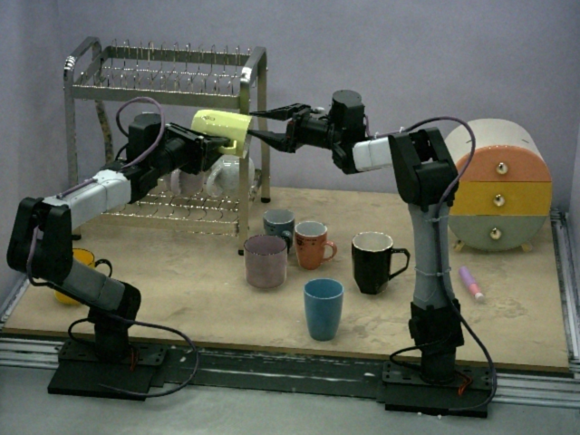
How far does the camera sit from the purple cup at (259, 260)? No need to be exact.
2.5 m.
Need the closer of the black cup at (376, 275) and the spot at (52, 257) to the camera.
The spot at (52, 257).
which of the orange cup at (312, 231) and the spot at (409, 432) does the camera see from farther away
The orange cup at (312, 231).
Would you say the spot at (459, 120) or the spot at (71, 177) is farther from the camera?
The spot at (71, 177).
